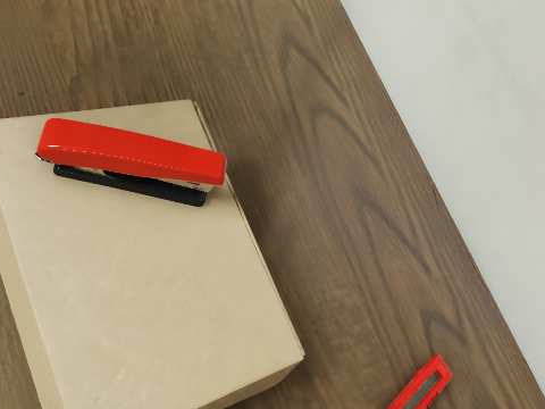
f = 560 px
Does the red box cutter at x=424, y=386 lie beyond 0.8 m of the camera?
No
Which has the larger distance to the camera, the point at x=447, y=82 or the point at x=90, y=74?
point at x=447, y=82
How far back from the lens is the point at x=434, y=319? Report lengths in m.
0.529
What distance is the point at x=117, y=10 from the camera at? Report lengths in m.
0.540
